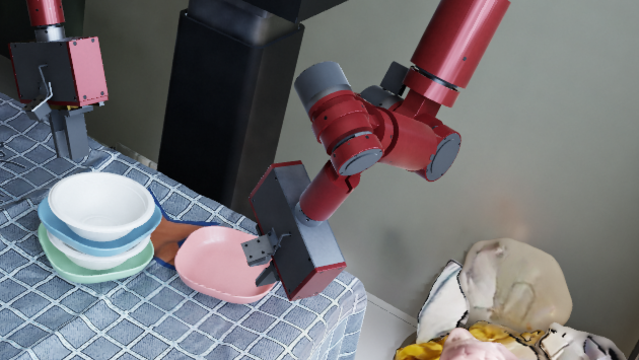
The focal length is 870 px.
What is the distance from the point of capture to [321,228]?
1039 millimetres

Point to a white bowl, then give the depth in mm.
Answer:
(120,207), 1217 mm

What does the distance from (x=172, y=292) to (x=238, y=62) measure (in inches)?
16.41

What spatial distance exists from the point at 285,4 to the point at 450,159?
1.169 ft

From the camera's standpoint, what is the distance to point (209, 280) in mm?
1224

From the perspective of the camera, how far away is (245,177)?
156.6cm

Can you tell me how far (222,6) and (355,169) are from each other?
559mm

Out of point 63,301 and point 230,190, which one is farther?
point 230,190

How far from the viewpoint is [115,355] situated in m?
1.07

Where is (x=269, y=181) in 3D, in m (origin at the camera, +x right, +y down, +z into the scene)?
(-0.062, 0.001, 1.069)

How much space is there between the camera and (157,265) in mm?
1232

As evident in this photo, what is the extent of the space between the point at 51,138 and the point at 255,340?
539 mm

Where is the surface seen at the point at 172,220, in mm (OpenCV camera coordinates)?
(-223, 62, 1325)

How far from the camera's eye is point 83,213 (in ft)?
3.94

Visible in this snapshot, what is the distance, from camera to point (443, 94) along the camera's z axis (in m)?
1.16

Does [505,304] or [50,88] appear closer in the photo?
[50,88]

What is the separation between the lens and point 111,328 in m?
1.11

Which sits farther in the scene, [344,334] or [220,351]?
[344,334]
